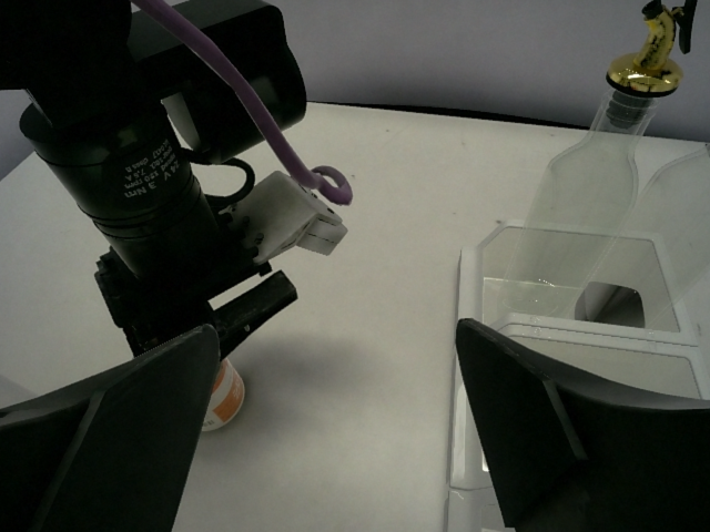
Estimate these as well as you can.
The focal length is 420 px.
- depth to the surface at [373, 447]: 369 millimetres
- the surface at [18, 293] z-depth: 501 millimetres
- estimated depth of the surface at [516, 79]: 635 millimetres
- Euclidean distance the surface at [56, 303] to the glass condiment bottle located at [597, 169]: 554 millimetres
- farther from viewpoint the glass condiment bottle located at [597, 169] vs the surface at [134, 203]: the glass condiment bottle located at [597, 169]
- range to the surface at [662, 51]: 210 millimetres
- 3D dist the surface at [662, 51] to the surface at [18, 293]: 639 millimetres
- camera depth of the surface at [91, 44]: 145 millimetres
